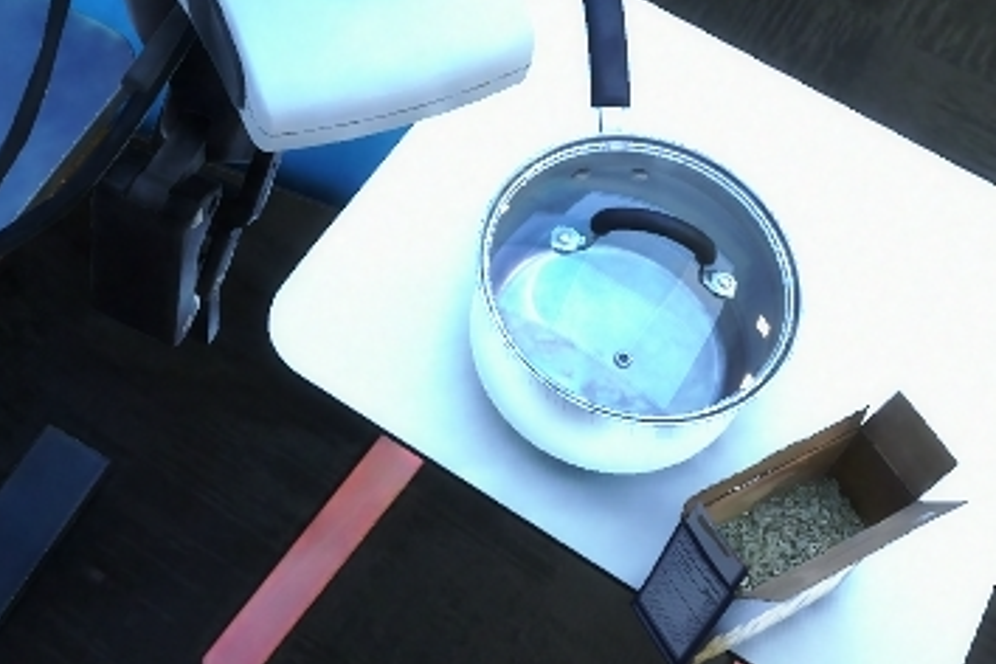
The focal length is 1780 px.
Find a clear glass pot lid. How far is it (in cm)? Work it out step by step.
Location: (634, 330)
Endpoints: (483, 281), (792, 281)
Size in the image = 792 - 483 = 309 px
Actual size ≈ 16.8 cm
Depth = focal length × actual size / size in the image = 1780 × 16.8 / 309 = 96.8 cm
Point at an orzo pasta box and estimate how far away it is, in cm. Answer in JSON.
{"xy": [907, 454], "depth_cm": 85.8}
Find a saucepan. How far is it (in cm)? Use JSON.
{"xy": [561, 420], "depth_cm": 94.3}
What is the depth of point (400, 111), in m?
0.37
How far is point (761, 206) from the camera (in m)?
0.98
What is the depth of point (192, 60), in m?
0.44
